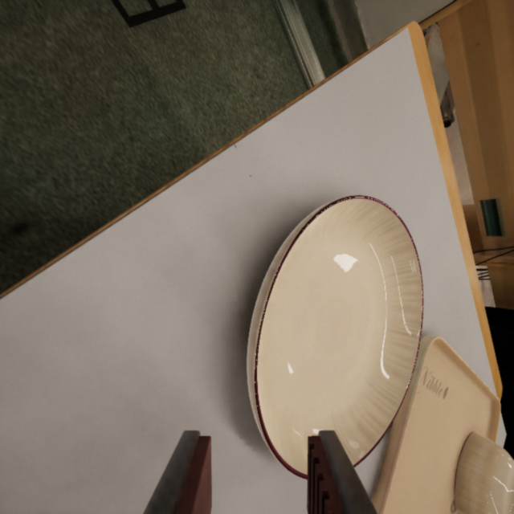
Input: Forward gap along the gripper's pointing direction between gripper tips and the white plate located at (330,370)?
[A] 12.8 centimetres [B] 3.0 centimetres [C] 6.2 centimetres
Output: [A] 12.8 centimetres
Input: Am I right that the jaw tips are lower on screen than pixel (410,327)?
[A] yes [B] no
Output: [A] yes
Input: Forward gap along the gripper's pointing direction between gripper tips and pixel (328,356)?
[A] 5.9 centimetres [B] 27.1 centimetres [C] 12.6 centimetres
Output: [C] 12.6 centimetres
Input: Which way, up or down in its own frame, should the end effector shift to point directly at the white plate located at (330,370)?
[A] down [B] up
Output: [A] down
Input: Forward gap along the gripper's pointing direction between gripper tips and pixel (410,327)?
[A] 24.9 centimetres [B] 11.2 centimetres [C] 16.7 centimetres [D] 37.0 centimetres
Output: [C] 16.7 centimetres
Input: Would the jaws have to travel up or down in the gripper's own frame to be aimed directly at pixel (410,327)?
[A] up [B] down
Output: [B] down
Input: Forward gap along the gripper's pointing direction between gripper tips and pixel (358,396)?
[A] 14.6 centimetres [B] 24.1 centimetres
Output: [A] 14.6 centimetres
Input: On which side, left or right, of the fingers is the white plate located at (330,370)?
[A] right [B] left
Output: [A] right
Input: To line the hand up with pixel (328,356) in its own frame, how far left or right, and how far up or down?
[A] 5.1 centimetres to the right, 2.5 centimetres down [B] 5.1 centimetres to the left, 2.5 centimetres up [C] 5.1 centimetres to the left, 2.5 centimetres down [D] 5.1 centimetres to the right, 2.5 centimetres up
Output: [A] 5.1 centimetres to the right, 2.5 centimetres down
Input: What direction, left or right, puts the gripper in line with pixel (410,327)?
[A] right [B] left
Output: [A] right
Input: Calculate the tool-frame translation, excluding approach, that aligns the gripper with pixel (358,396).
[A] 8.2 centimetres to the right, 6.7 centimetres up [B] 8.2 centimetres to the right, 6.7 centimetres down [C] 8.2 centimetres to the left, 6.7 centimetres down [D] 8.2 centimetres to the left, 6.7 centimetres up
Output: [B] 8.2 centimetres to the right, 6.7 centimetres down
